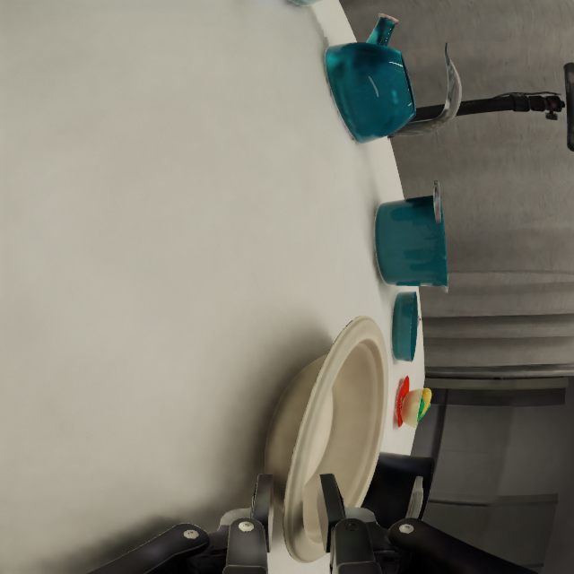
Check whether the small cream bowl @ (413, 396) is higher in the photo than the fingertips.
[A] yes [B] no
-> A
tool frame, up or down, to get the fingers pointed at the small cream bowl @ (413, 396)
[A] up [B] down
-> B
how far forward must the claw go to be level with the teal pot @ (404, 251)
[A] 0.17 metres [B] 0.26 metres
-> A
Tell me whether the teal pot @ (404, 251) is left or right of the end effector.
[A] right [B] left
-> A
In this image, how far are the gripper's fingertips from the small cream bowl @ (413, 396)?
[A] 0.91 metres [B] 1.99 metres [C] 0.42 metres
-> C
